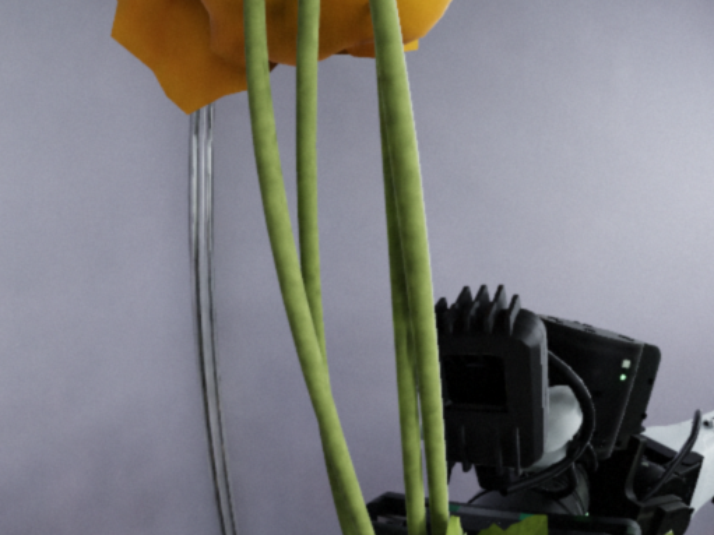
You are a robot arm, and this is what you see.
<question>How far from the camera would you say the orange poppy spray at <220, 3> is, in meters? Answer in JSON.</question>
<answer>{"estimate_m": 0.066}</answer>
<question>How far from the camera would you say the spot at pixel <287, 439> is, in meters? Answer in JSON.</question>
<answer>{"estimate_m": 0.778}</answer>
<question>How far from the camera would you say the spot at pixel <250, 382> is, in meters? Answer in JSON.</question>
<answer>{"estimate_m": 0.786}</answer>
